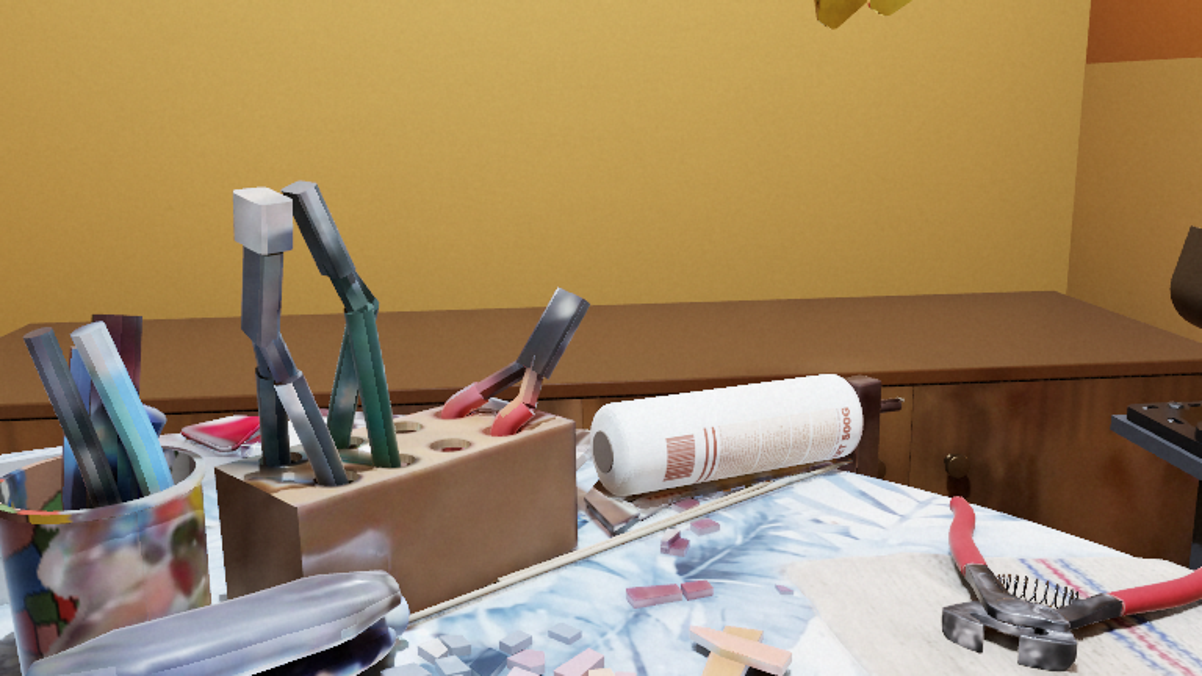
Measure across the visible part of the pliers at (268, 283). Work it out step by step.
Real size ≈ 12.3 cm
Opposite edges: (249, 187), (299, 441)
Apparent size = √((299 - 249)² + (441 - 187)²) = 259 px
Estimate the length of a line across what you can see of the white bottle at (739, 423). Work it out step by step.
Real size ≈ 5.9 cm
Opposite edges: (734, 386), (746, 473)
Apparent size = √((746 - 734)² + (473 - 386)²) = 88 px
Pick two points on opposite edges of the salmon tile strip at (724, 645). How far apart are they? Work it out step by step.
Real size ≈ 5.2 cm
Opposite edges: (688, 635), (789, 665)
Apparent size = √((789 - 688)² + (665 - 635)²) = 105 px
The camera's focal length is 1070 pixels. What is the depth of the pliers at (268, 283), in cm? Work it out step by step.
Distance = focal length · real size / apparent size = 1070 · 12.3 / 259 = 50.8 cm
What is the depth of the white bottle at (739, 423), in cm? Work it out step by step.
Distance = focal length · real size / apparent size = 1070 · 5.9 / 88 = 71.7 cm
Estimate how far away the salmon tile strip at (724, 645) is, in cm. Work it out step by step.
Distance = focal length · real size / apparent size = 1070 · 5.2 / 105 = 53.0 cm
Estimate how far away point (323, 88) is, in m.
1.703
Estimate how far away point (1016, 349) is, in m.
1.452
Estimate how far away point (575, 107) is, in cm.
174.2
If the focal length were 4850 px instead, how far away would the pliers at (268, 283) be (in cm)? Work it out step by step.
Distance = focal length · real size / apparent size = 4850 · 12.3 / 259 = 230.3 cm
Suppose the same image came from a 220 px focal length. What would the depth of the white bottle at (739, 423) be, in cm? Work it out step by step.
Distance = focal length · real size / apparent size = 220 · 5.9 / 88 = 14.8 cm
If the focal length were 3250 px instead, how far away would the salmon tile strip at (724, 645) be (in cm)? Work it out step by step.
Distance = focal length · real size / apparent size = 3250 · 5.2 / 105 = 161.0 cm
